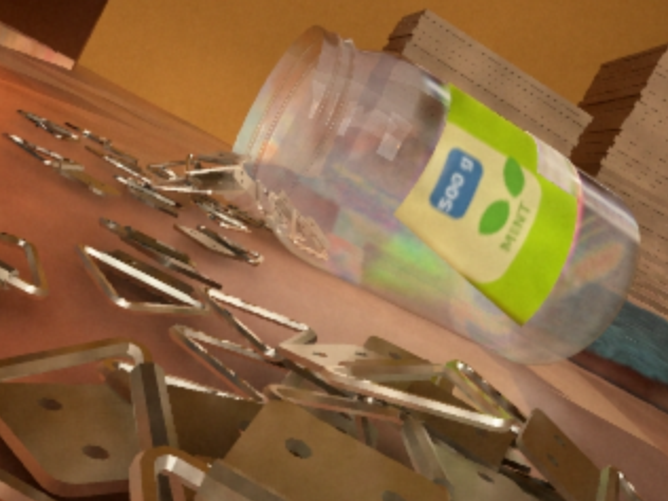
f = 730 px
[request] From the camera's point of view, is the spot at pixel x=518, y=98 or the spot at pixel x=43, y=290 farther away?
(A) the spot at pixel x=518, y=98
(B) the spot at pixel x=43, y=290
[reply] A
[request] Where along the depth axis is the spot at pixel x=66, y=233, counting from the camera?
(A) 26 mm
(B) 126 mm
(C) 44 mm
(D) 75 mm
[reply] B
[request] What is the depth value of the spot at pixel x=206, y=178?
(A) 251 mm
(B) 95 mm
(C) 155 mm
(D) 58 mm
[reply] A
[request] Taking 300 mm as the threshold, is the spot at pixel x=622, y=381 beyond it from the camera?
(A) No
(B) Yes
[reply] B
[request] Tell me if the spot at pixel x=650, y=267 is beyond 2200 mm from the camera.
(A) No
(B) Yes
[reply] A
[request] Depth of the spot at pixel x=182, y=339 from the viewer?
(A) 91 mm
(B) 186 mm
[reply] A
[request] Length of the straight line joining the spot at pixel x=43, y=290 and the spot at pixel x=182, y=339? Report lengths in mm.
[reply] 19 mm.
